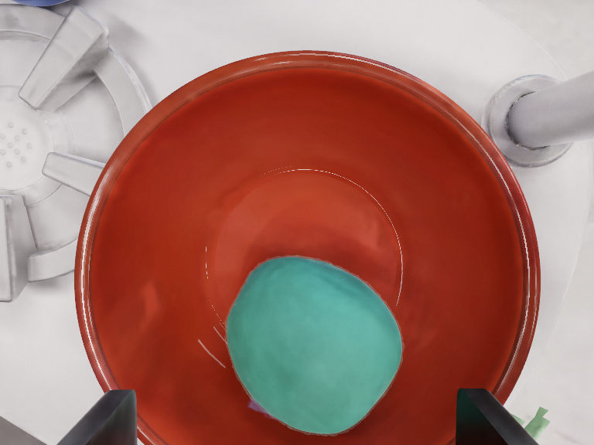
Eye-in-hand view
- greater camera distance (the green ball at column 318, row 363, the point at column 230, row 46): the point at column 230, row 46
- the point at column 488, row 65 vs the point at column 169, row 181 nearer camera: the point at column 169, row 181
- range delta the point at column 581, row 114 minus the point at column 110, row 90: -56 millimeters
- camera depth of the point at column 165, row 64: 244 millimeters
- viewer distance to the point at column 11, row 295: 227 millimeters
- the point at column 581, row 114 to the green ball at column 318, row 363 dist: 126 millimeters
